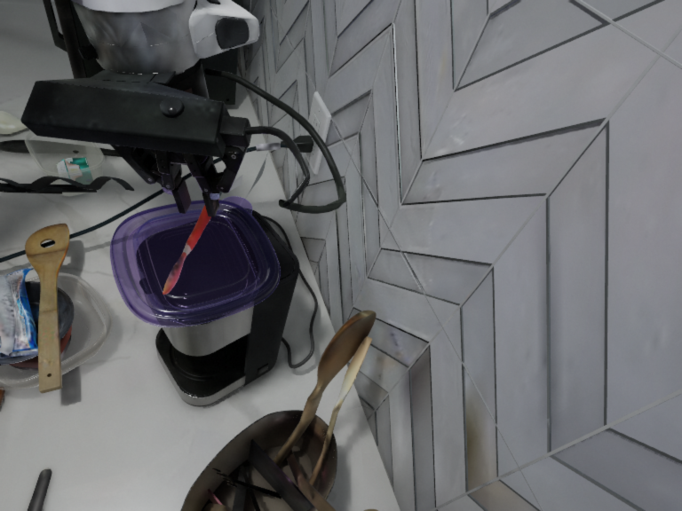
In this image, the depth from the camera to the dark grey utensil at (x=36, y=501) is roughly 0.498 m.
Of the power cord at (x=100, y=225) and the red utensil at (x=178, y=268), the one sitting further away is the power cord.
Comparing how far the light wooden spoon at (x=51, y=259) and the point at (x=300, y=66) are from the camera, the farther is the point at (x=300, y=66).
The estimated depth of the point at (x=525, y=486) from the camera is 0.363 m.
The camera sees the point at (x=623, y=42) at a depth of 0.250 m.
